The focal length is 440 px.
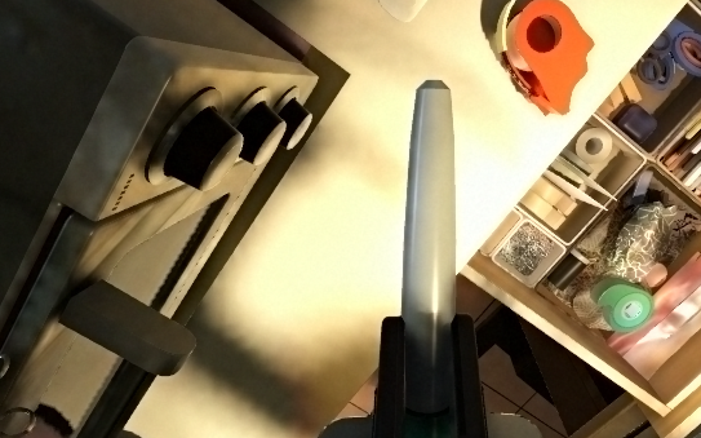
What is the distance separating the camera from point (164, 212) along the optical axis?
0.770ft

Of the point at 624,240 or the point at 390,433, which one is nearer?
the point at 390,433

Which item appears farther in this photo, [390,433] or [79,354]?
[79,354]

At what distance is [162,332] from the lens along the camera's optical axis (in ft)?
0.68

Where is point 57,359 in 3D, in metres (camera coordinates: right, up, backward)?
(-0.133, -0.067, -0.234)

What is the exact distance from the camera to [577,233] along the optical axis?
54.5cm

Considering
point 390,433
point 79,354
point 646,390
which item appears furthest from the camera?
point 646,390

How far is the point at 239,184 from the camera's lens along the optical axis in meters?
0.34

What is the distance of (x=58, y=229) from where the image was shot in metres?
0.18

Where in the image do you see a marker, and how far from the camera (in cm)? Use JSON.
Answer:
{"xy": [433, 167], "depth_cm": 10.5}

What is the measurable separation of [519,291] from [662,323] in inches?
8.50

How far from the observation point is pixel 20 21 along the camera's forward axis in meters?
0.16

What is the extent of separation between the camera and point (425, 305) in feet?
0.36

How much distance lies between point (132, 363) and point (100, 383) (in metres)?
0.20

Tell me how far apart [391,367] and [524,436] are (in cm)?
3.3

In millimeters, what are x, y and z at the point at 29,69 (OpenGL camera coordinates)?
(-101, 48, -164)

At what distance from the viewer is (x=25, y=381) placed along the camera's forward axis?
21.5 cm

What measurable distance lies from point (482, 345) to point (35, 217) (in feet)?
4.44
